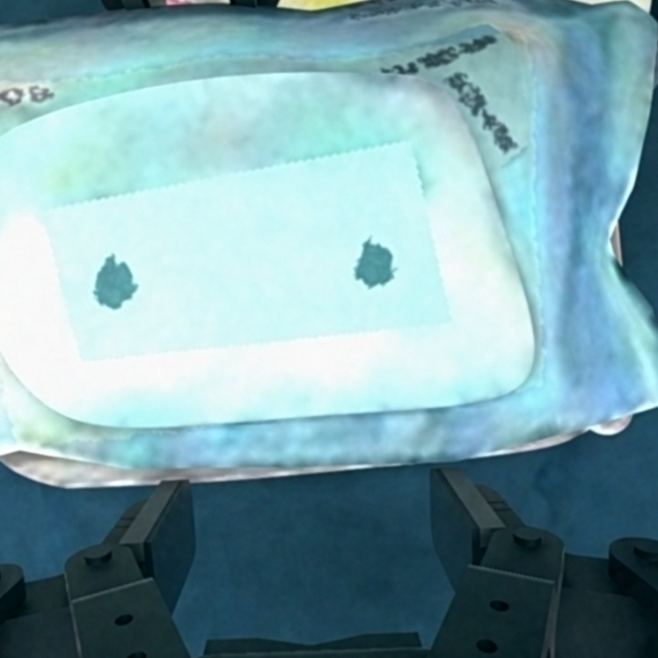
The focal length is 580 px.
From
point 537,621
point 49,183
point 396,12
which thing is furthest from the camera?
point 396,12

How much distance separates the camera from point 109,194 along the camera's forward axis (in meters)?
0.124

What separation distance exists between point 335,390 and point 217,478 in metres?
0.050

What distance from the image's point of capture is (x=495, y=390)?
13.1 centimetres

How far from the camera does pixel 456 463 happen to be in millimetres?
213

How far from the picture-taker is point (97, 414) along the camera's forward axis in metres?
0.123

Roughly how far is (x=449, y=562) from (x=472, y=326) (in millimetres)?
55

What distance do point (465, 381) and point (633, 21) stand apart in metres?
0.105

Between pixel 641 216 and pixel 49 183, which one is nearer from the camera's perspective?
pixel 49 183

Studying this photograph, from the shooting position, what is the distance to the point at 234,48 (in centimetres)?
13.5

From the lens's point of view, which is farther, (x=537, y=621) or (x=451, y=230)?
(x=451, y=230)

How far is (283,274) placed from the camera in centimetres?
12.7

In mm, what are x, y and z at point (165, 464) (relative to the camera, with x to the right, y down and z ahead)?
(-40, 33, 138)

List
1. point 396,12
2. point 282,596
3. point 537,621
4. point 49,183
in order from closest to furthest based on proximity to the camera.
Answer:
point 537,621 < point 49,183 < point 396,12 < point 282,596

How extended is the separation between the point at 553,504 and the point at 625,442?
0.113 feet

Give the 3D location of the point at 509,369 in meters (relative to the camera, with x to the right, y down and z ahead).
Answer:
(0.040, 0.009, 0.131)

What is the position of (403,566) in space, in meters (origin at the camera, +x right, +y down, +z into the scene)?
(0.027, 0.087, 0.208)

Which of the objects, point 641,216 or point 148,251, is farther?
point 641,216

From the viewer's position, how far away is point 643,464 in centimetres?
21.5

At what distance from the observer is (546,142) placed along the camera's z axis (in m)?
0.142

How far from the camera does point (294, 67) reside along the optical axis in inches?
5.34

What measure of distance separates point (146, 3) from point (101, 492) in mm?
159

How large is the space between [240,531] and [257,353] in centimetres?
10.8
